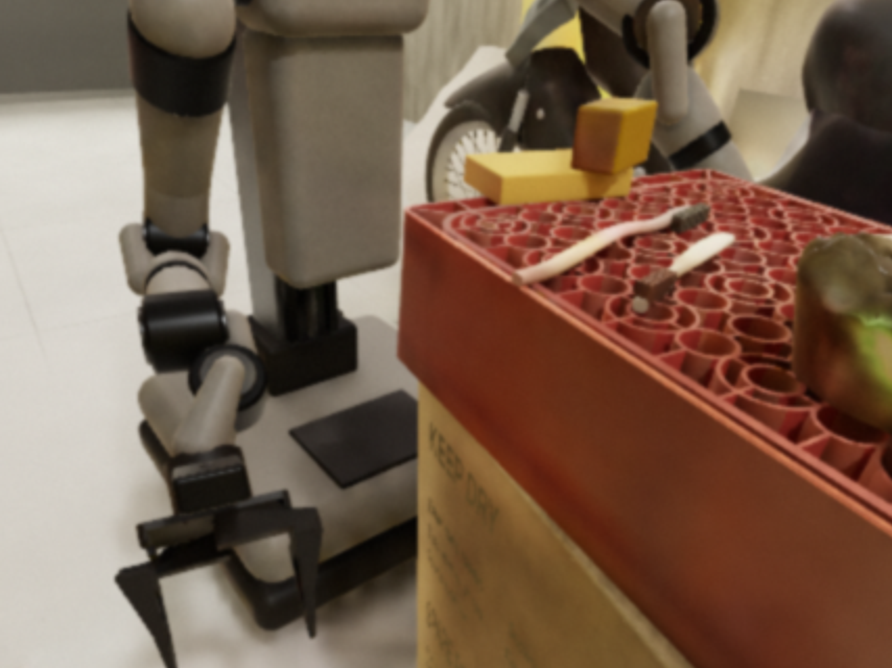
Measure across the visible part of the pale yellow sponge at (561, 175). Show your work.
Actual size ≈ 12.6 cm
Edge pixels: (463, 180), (632, 172)
Size in pixels = sqrt((632 - 463)^2 + (180 - 172)^2) = 169 px
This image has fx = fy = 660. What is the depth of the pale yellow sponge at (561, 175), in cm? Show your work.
Distance from the camera = focal length * actual size / size in pixels = 660 * 12.6 / 169 = 49.2 cm
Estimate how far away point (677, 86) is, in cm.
65.1
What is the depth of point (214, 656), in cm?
87.0
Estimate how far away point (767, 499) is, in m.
0.242
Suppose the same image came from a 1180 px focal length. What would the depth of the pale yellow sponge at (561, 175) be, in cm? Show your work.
Distance from the camera = focal length * actual size / size in pixels = 1180 * 12.6 / 169 = 88.0 cm
